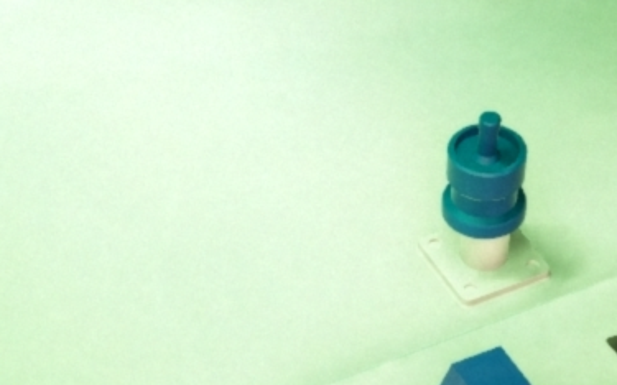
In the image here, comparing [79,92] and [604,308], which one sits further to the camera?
[79,92]

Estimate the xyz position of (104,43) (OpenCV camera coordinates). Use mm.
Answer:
(-38, -28, 669)

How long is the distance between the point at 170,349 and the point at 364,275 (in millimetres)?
38

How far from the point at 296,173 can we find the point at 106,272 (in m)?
0.042

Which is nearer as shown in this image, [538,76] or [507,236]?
[507,236]

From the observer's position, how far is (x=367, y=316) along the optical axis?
24.37 inches

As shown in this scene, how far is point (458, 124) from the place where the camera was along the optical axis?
2.149 feet

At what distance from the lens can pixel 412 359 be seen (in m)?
0.600

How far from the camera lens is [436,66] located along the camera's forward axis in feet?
2.186

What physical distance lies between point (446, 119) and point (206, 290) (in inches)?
2.44

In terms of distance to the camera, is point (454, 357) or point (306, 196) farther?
point (306, 196)

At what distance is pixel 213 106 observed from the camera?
2.156 ft

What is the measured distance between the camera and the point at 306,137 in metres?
0.652

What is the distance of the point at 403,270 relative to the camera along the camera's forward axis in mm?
627

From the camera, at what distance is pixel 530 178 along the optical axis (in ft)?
2.116

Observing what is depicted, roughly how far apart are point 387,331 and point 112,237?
0.173ft

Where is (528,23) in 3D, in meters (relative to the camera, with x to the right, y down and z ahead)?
(0.041, -0.032, 0.676)
